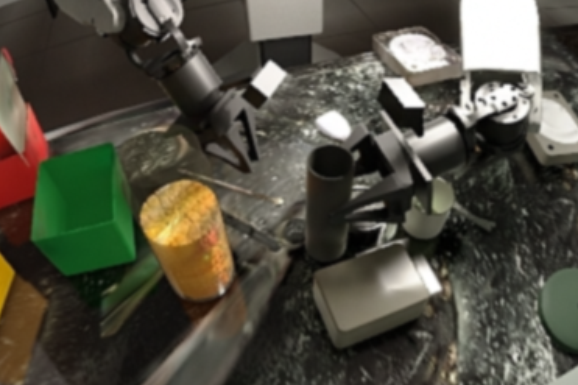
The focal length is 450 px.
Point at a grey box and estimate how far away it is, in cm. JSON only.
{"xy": [396, 290], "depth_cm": 43.6}
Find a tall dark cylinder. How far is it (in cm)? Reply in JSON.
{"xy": [332, 158], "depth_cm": 44.6}
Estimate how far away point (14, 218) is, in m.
0.592
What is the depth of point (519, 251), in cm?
50.4
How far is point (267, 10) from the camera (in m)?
0.901
